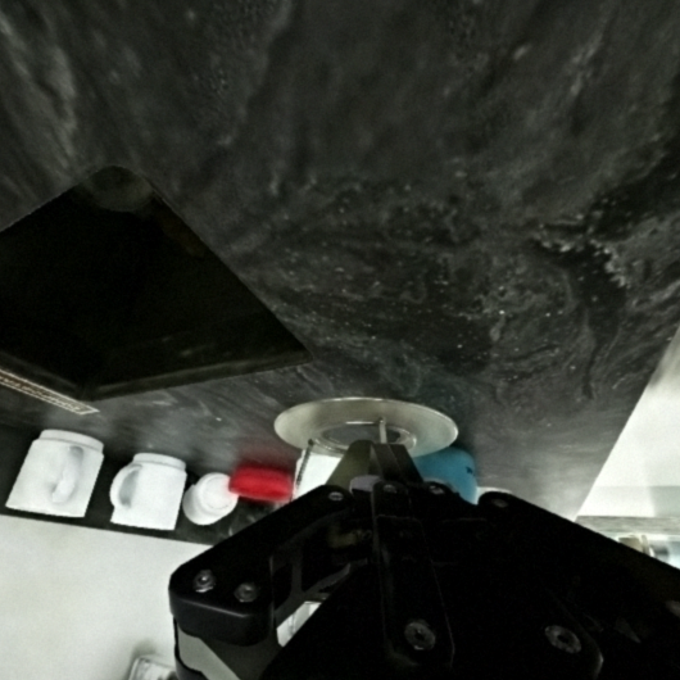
To line the hand up with the white cylindrical container near (204, 507), how far left or right, and how far up or down, in inches? Just the number. Use signs: + is left and down. 7.5, 8.9
Can you see if the white mug near (69, 479) is left of the fingertips? Return a boolean. true
How far forward of the tool tip is the white cylindrical container near (204, 507), along the tool axis, in inches? Just the number. 12.3
gripper pushed 15 in where it points... still short of the white mug near (69, 479)? Return a boolean. false
